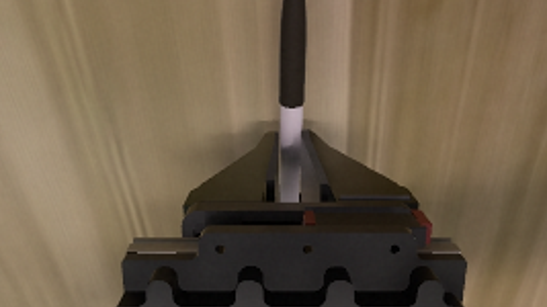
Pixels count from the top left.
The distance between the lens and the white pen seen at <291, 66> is 16.1 centimeters.
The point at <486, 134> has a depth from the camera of 22.7 centimeters.
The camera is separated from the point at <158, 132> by 21.5 centimeters.
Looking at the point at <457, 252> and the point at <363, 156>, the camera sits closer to the point at <457, 252>.
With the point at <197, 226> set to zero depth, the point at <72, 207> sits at 13.0 centimeters.
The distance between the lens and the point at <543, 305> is 31.6 centimeters.
